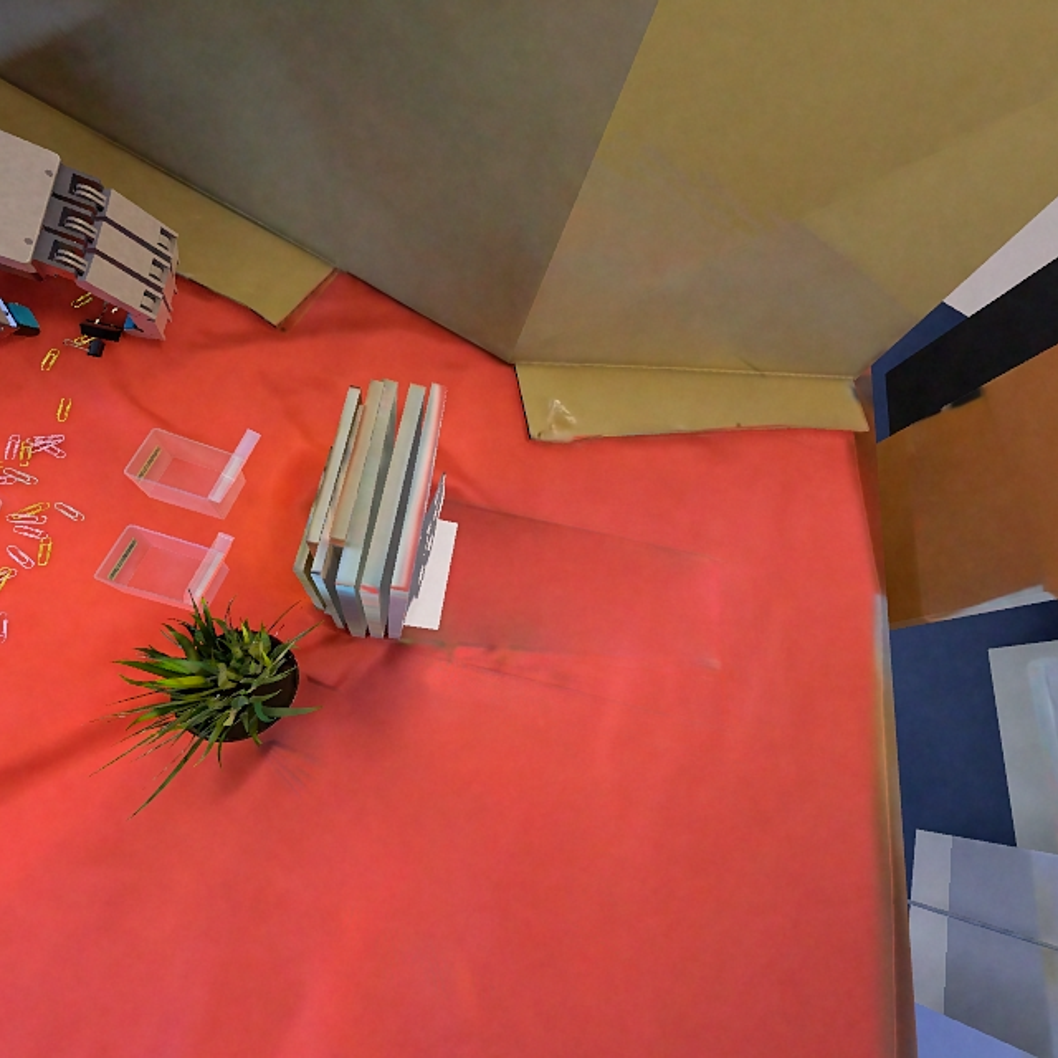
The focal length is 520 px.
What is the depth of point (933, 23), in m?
0.477
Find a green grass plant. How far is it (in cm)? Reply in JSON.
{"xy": [233, 671], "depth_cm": 42.1}
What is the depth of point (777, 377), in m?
0.967
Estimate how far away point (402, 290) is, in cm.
69.1
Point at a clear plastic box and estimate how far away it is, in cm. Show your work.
Location: (136, 556)
Edges: (153, 601), (171, 537)
Size in the image = sqrt((171 - 153)^2 + (601 - 537)^2) = 66 px
Physical size ≈ 6.0 cm
Depth = focal length * physical size / size in the image = 520 * 6.0 / 66 = 47.3 cm
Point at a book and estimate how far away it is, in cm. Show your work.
Location: (367, 427)
Edges: (333, 552), (376, 380)
Size in the image = sqrt((376 - 333)^2 + (552 - 380)^2) = 177 px
Physical size ≈ 14.2 cm
Depth = focal length * physical size / size in the image = 520 * 14.2 / 177 = 41.7 cm
